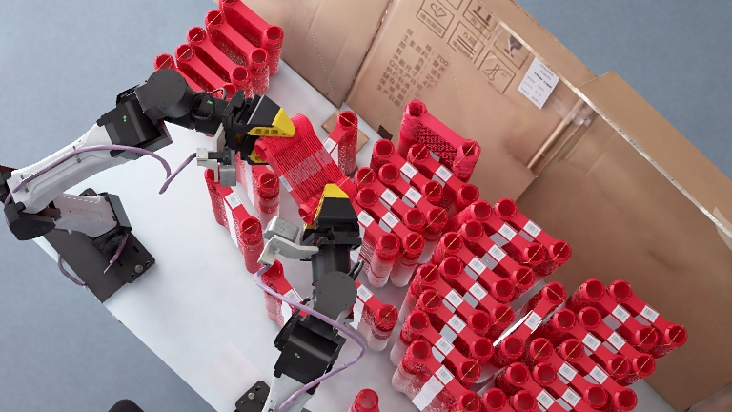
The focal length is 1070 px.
Depth comparison of the spot at 731,60 and the spot at 211,312: the farther is the spot at 731,60.
Depth comparison of the spot at 728,159 and the spot at 315,7: the farther is the spot at 728,159.
Depth comparison of the spot at 3,86 and the spot at 618,403: the farther is the spot at 3,86.
The z-distance from the camera to the spot at 445,384 is 1.70m.
Going straight from the spot at 445,384 to the spot at 731,60 covers 1.74m.
